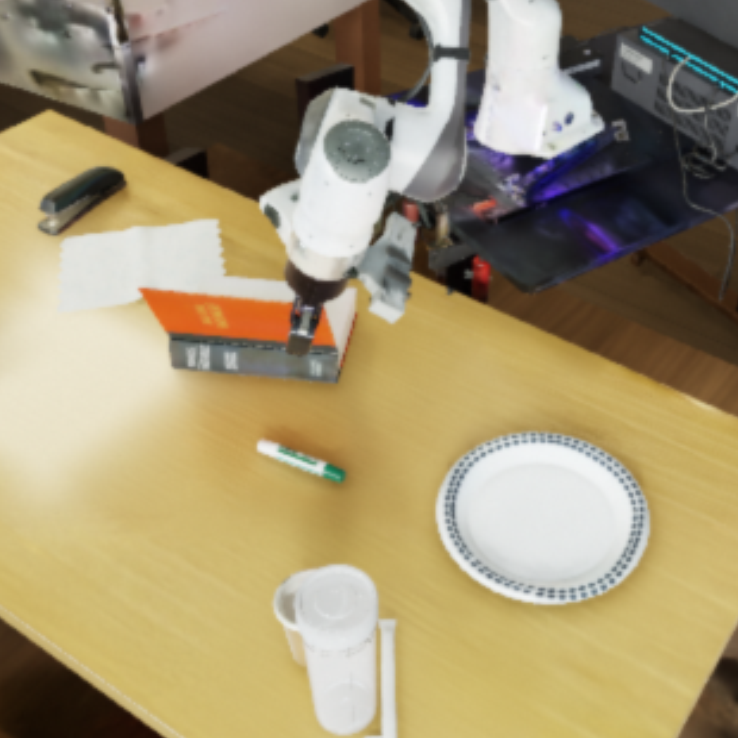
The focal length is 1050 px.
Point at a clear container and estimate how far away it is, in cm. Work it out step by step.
Position in the image: (348, 691)
Edge pixels: (312, 689), (375, 678)
Apparent size = sqrt((375 - 312)^2 + (689 - 678)^2) = 64 px
Real size ≈ 6.2 cm
Depth = focal length * real size / apparent size = 1050 * 6.2 / 64 = 101.7 cm
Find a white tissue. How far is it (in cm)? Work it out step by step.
Position in the image: (84, 279)
Edge pixels: (57, 276), (220, 251)
Apparent size = sqrt((220 - 57)^2 + (276 - 251)^2) = 165 px
Real size ≈ 24.6 cm
Depth = focal length * real size / apparent size = 1050 * 24.6 / 165 = 156.5 cm
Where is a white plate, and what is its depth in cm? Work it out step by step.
Position in the image: (541, 513)
Edge pixels: (438, 518), (649, 518)
Apparent size = 649 - 438 = 211 px
Real size ≈ 26.1 cm
Depth = focal length * real size / apparent size = 1050 * 26.1 / 211 = 129.9 cm
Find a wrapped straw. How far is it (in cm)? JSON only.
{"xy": [386, 663], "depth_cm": 114.0}
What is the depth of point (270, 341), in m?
1.43
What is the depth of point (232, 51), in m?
2.64
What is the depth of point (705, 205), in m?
1.72
